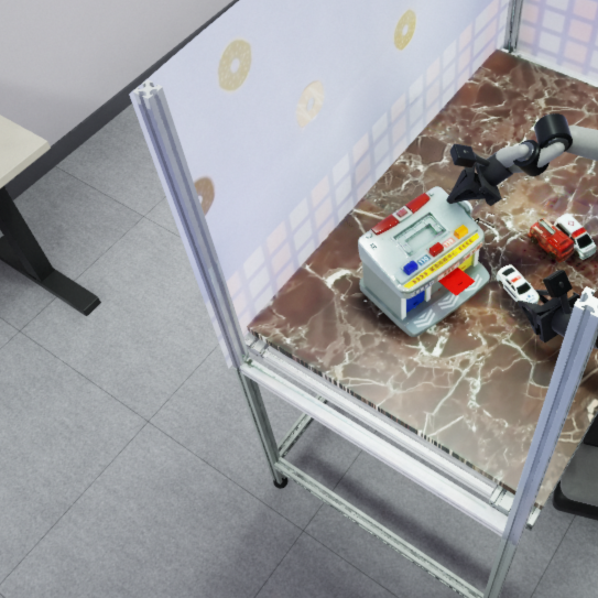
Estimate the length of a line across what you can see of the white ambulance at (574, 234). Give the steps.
Physical size ≈ 11.0 cm
Opposite edges: (561, 216), (590, 256)
Apparent size = √((590 − 561)² + (256 − 216)²) = 49 px
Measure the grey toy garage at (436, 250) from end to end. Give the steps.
Physical size ≈ 27.7 cm
Opposite edges: (371, 300), (475, 222)
Apparent size = √((475 − 371)² + (300 − 222)²) = 130 px
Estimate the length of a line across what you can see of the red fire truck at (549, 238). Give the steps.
Physical size ≈ 10.8 cm
Opposite edges: (533, 224), (570, 256)
Apparent size = √((570 − 533)² + (256 − 224)²) = 49 px
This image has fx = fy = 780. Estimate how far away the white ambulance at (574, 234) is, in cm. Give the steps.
Depth = focal length × physical size / apparent size = 780 × 11.0 / 49 = 175.1 cm
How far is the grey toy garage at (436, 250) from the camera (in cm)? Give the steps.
Depth = focal length × physical size / apparent size = 780 × 27.7 / 130 = 166.2 cm
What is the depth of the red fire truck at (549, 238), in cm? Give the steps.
Depth = focal length × physical size / apparent size = 780 × 10.8 / 49 = 171.9 cm
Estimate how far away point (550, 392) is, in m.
1.001
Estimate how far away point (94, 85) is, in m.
3.080
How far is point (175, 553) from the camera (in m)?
2.161
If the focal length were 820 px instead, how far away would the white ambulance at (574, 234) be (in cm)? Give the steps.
Depth = focal length × physical size / apparent size = 820 × 11.0 / 49 = 184.1 cm
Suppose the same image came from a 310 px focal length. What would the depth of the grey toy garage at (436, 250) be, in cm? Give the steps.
Depth = focal length × physical size / apparent size = 310 × 27.7 / 130 = 66.1 cm
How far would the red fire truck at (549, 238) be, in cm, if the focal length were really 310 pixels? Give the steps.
Depth = focal length × physical size / apparent size = 310 × 10.8 / 49 = 68.3 cm
